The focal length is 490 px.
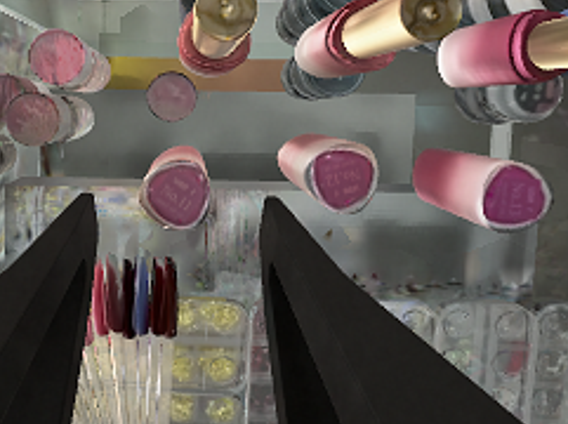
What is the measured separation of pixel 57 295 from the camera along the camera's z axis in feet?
0.266

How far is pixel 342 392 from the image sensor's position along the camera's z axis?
69 millimetres

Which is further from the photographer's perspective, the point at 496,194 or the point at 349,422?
the point at 496,194

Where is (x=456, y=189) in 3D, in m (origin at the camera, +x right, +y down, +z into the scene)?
(0.061, -0.010, 0.198)

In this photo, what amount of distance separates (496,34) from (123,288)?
175 millimetres

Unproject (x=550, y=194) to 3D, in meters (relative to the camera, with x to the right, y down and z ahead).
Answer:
(0.086, -0.008, 0.187)

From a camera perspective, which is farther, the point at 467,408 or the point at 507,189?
the point at 507,189

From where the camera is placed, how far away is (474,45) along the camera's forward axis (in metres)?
0.194

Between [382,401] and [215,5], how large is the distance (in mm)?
89

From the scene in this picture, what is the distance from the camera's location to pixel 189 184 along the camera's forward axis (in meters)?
0.161

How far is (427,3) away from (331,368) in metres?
0.090

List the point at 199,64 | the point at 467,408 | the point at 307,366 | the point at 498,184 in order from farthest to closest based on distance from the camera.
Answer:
1. the point at 498,184
2. the point at 199,64
3. the point at 307,366
4. the point at 467,408

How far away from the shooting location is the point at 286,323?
10.7cm

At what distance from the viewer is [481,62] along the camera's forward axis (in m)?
0.192

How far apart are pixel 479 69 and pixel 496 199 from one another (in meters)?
0.050

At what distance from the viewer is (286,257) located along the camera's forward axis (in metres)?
0.093

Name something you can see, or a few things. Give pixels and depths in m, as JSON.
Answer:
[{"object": "pink nail polish bottle", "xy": [312, 55], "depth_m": 0.182}, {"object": "nail color swatch ring", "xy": [126, 420], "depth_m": 0.224}]

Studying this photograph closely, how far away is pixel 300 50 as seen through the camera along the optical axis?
196 mm
